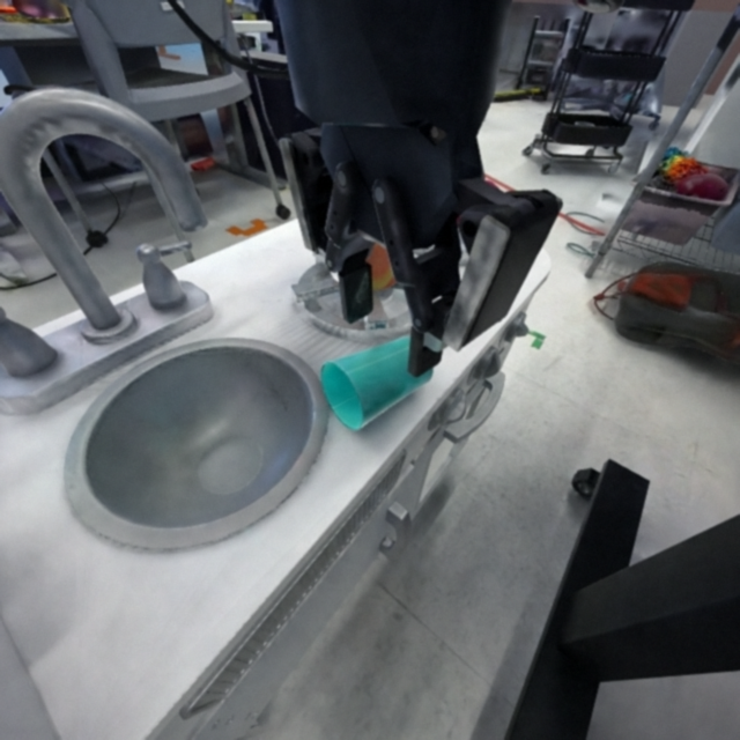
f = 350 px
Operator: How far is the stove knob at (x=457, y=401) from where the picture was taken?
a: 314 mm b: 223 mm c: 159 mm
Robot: a
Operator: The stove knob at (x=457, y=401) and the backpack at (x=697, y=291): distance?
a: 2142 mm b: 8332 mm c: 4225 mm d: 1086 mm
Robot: d
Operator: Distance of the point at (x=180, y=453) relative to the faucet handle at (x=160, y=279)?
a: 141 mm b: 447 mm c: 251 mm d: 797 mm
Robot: a
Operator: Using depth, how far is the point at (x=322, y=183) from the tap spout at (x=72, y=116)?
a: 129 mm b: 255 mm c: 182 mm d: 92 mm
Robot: a
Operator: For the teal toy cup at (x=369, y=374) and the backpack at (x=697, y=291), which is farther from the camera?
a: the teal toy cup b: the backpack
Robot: b
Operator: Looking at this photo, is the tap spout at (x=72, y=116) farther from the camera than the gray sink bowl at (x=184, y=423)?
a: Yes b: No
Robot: b
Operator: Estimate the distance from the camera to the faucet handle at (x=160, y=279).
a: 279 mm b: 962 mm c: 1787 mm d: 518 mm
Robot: a
